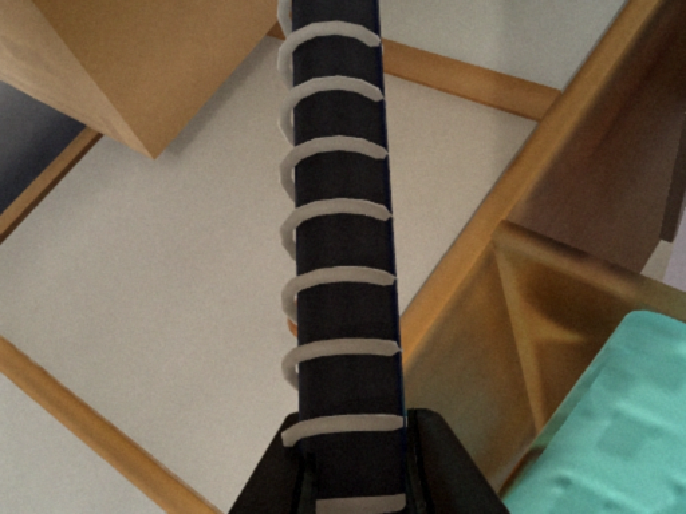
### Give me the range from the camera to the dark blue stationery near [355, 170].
around 9.6 cm

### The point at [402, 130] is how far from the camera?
around 39.5 cm

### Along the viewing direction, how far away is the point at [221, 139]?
around 43.1 cm

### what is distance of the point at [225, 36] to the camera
around 42.7 cm

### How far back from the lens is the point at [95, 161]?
around 45.2 cm

